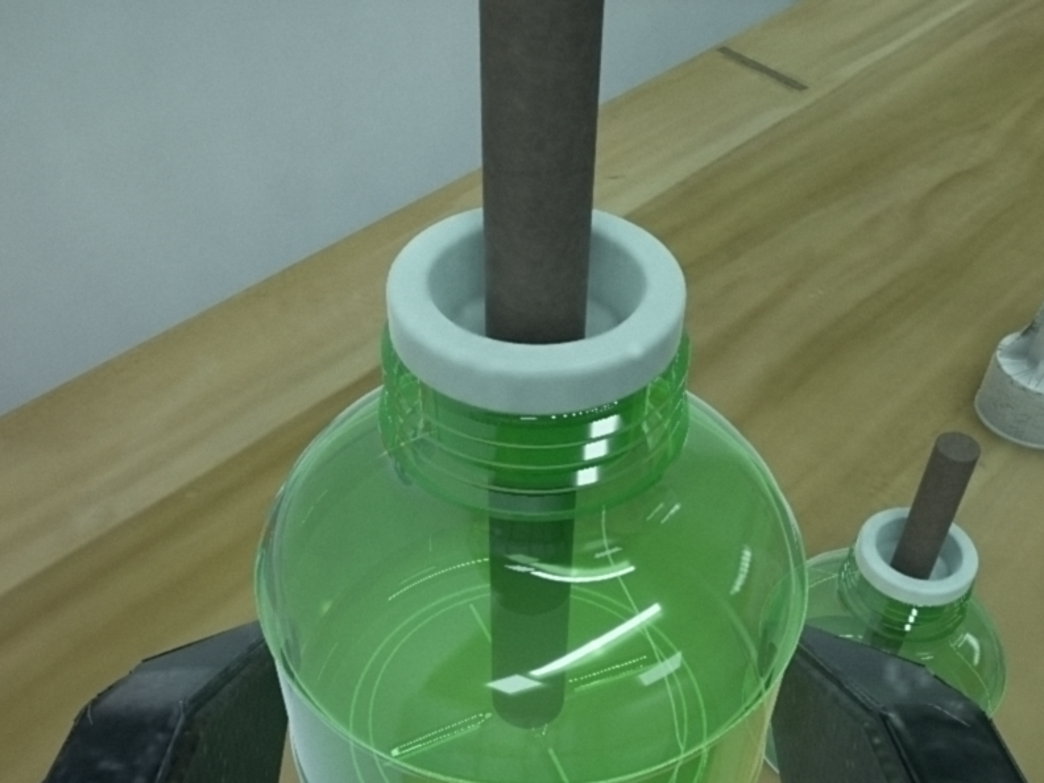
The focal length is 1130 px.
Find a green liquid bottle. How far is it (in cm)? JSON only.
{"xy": [570, 676], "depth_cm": 7.7}
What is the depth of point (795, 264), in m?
0.348
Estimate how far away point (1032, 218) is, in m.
0.369
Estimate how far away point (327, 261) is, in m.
0.346
